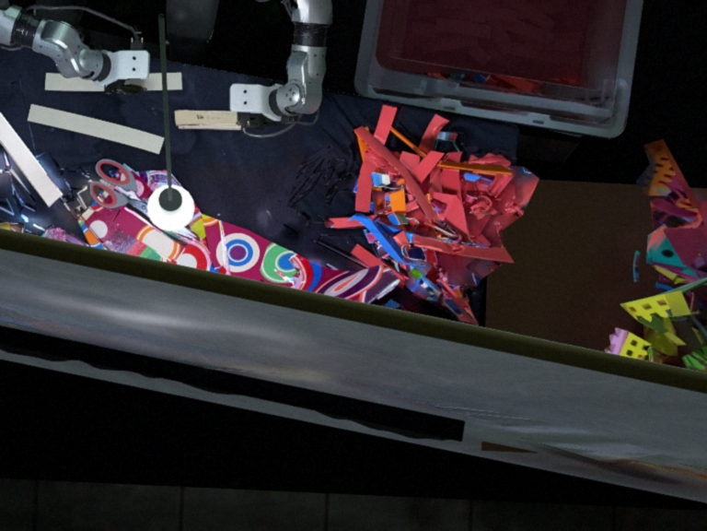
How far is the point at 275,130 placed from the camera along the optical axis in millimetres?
4551

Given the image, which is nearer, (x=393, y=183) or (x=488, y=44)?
(x=393, y=183)

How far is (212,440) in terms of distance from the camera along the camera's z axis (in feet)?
17.059

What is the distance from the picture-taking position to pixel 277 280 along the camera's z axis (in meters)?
4.467

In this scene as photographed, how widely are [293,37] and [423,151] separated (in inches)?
34.26

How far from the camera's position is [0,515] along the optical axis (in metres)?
5.150

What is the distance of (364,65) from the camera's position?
4823 mm

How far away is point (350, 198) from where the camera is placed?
4.541 metres

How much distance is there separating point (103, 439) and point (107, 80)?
3.419 feet

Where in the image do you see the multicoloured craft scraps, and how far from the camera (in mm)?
(682, 260), 4765 mm

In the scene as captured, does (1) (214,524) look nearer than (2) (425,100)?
No

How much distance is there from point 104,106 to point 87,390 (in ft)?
2.831

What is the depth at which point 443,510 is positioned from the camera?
5.209 m

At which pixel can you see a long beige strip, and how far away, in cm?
(99, 129), 452.7 cm

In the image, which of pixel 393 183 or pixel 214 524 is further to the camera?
pixel 214 524

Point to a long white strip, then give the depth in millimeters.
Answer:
[14,143], 4511 millimeters

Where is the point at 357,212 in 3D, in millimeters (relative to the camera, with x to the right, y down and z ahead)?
(7, -96, 4539)

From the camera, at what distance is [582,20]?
16.411 ft

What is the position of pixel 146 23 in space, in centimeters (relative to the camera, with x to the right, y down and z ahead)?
(-43.9, -51.3, 532.1)

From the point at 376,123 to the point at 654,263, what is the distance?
2.048 ft
